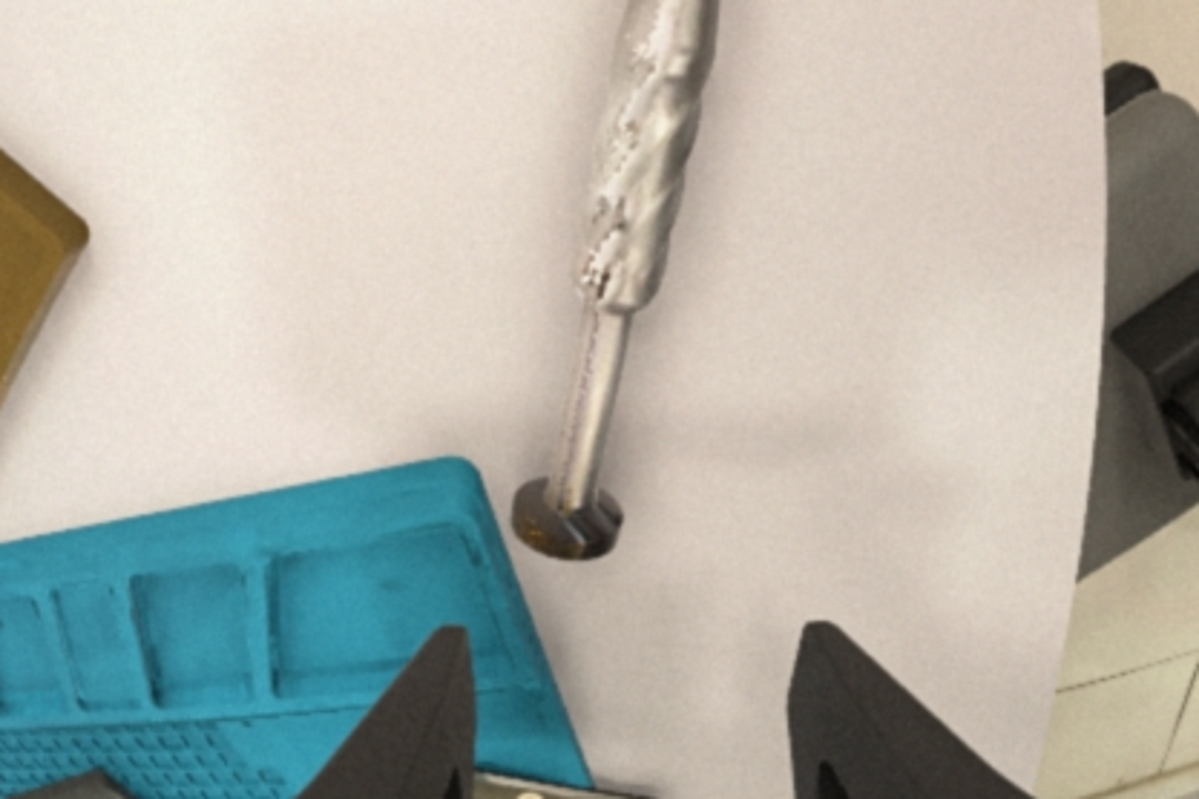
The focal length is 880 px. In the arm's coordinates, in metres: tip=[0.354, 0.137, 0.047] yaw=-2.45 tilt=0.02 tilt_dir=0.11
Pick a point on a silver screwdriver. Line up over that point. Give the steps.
Silver screwdriver: pixel (622, 268)
Where the gripper would land: (622, 387)
Gap right in the image ≈ -0.001 m
Gap up in the image ≈ 0.027 m
Image right, in the arm's axes = (cos(yaw), sin(yaw)) = (cos(-2.45), sin(-2.45)) = (-0.770, -0.638)
Image up, in the arm's axes = (-sin(yaw), cos(yaw)) = (0.638, -0.770)
Move = gap right · image right + gap up · image up = -0.001 · (-0.770, -0.638) + 0.027 · (0.638, -0.770) = (0.018, -0.020) m
New position = tip + move = (0.354, 0.137) + (0.018, -0.020) = (0.372, 0.117) m
Length of the move = √(0.018² + (-0.020)²) = 0.027 m
Already lined up (within 0.02 m)? 0.027 ≥ 0.02, so no
